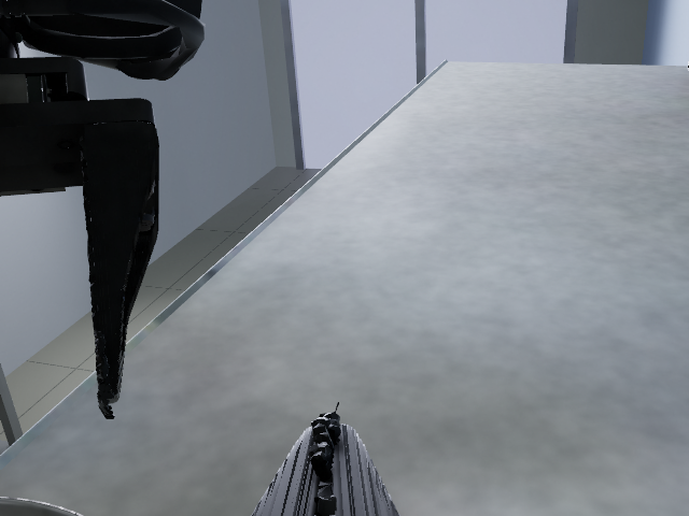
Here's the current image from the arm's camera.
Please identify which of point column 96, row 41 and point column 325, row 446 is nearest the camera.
point column 325, row 446

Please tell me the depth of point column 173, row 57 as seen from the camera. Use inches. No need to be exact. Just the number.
10

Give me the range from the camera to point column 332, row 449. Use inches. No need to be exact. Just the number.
3

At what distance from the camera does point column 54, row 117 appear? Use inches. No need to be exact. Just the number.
8

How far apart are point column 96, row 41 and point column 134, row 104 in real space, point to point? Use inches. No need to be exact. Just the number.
3

